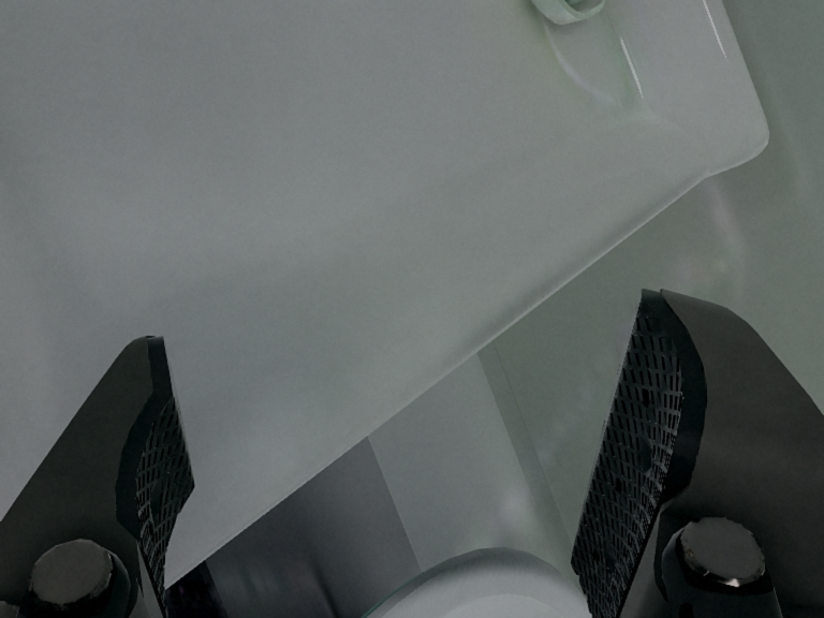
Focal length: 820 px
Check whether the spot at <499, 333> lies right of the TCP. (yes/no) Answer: yes
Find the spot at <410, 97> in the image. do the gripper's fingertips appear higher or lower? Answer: lower
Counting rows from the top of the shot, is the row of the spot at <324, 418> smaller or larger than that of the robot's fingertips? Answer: larger
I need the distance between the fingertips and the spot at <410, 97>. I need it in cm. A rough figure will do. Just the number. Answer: 23
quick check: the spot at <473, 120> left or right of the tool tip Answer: right
